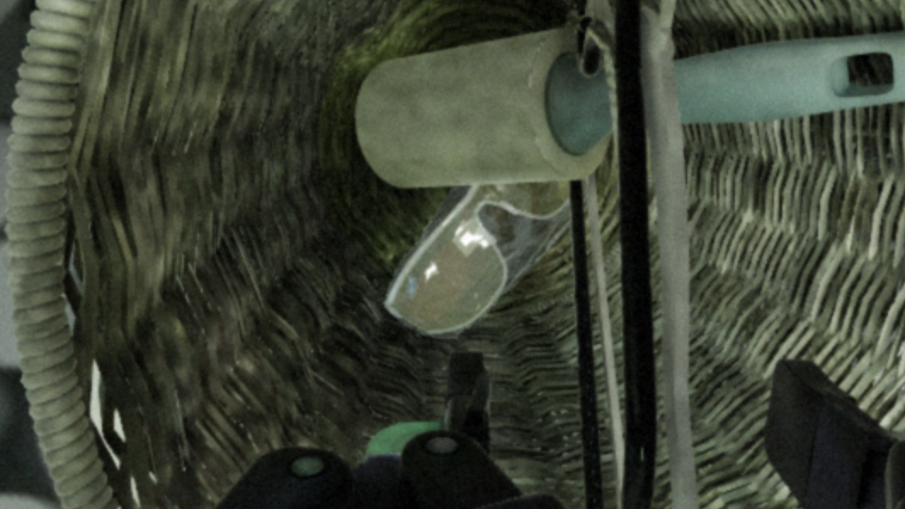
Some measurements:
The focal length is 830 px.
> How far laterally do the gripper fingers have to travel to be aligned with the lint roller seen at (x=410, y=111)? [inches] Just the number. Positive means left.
+2.2
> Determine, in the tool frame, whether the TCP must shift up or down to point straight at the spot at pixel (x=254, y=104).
up
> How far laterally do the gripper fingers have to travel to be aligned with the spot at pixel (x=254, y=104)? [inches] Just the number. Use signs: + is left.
+4.1
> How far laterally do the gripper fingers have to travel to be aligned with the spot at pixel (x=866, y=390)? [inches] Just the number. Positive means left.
-4.3
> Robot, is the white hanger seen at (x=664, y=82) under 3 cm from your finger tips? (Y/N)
N.
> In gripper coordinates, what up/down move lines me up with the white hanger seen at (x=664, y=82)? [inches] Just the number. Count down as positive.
-2.4
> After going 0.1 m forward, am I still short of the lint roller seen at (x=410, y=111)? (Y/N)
Y.
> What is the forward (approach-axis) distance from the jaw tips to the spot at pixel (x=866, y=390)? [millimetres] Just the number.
109
